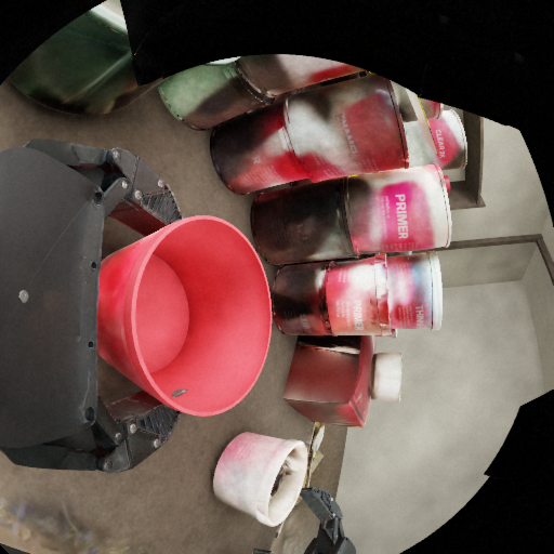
**Quick sanity check: the paint can near (318, 207) more than 7.1 inches out from the camera? Reply YES or NO.**
YES.

**Pixel (110, 40) is how far from the camera? Use inches. Digits only.**
2.9

**What's the depth to pixel (118, 439)? Use inches. Digits only.**
3.2

**camera to pixel (212, 352) distance pls
Use inches. Digits only.**
7.7

**need distance pixel (172, 348) to pixel (246, 62)
Use inches. Digits only.**
10.2

